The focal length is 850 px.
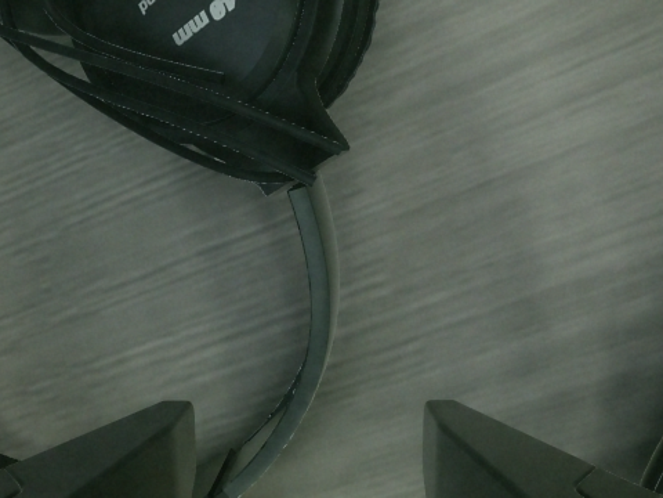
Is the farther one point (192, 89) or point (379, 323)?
point (379, 323)

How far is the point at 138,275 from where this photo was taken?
0.235 m

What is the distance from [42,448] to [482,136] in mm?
148

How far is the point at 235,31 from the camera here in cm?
17.3

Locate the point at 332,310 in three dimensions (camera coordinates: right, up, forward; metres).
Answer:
(0.000, -0.013, 0.184)

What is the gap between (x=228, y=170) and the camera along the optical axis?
17.9 centimetres

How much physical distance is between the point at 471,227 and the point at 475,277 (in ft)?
0.040

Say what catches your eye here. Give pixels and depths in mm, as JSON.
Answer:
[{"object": "black headphones", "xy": [264, 119], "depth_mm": 171}]

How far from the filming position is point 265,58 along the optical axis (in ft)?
0.561

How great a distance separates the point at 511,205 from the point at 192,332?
90mm

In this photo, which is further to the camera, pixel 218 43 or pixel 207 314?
pixel 207 314

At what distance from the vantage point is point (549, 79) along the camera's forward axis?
0.206 m

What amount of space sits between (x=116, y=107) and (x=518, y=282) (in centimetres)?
10.2

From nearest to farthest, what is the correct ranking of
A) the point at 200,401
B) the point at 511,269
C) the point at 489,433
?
the point at 489,433, the point at 511,269, the point at 200,401

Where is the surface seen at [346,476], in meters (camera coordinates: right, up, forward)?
(0.004, -0.056, 0.212)

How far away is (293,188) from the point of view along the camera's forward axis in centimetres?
17.6

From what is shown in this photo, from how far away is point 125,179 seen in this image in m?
0.239

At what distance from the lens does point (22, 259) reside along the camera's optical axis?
0.247 metres
